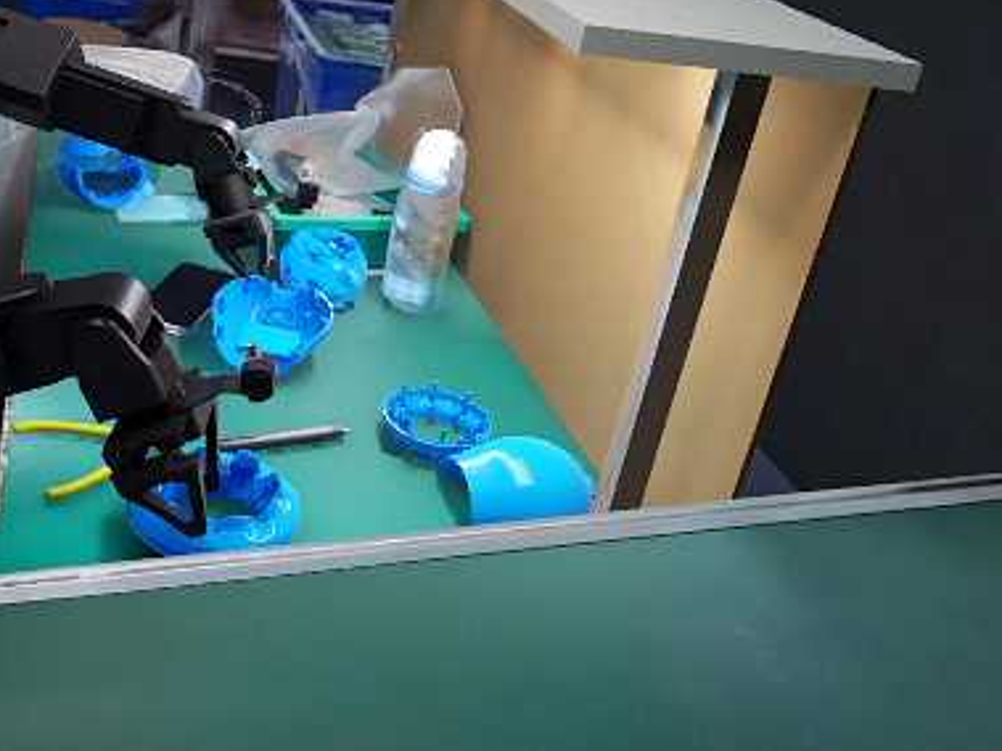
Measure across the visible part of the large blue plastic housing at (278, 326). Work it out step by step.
Physical size ~ 13.0 cm
Opposite edges: (214, 318), (327, 332)
Apparent size = sqrt((327 - 214)**2 + (332 - 318)**2) = 114 px
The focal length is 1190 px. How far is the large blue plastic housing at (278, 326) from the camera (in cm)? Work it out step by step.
Distance from the camera = focal length * physical size / apparent size = 1190 * 13.0 / 114 = 135.7 cm
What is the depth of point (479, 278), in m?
1.563
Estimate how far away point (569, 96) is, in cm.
133.3
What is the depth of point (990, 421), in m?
2.190
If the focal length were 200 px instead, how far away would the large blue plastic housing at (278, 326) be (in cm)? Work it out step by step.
Distance from the camera = focal length * physical size / apparent size = 200 * 13.0 / 114 = 22.8 cm
